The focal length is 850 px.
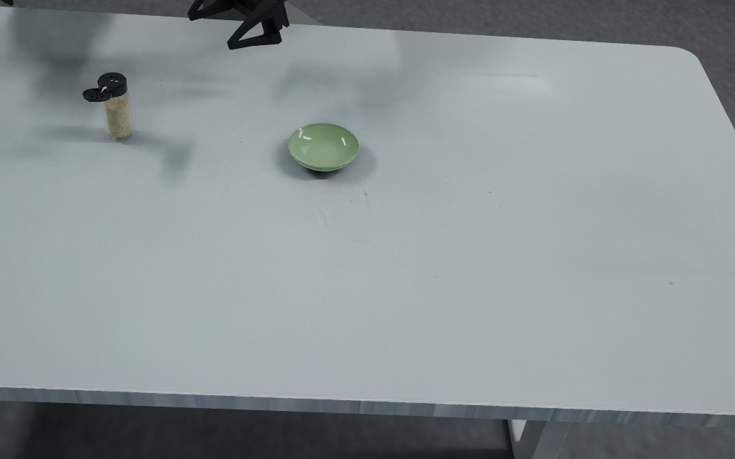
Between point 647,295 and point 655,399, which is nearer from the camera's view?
point 655,399

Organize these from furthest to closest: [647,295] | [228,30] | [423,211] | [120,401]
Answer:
[228,30] > [423,211] > [647,295] > [120,401]

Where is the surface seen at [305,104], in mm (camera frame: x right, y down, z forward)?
(-94, -189, 1282)

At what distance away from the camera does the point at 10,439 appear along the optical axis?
5.684ft

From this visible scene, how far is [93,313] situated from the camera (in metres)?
0.966

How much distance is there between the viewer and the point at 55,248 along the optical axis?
3.393 ft

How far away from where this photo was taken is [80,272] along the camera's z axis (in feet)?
3.309

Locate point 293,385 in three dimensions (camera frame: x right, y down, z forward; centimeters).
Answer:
(-7.9, 16.8, 91.4)

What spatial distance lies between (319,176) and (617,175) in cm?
42.5

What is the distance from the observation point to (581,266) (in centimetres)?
107.4

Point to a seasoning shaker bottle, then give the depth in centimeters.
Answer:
[118,120], 115.8 centimeters

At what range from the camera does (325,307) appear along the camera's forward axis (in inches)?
39.22

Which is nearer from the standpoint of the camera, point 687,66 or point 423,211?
point 423,211

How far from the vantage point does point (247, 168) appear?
116.7cm

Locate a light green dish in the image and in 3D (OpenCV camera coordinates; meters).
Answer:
(338, 148), at (-0.041, -0.114, 1.202)

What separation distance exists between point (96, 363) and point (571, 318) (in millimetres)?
546

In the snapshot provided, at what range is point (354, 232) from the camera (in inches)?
42.94

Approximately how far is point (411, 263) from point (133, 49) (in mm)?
620

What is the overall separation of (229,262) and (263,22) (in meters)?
0.367
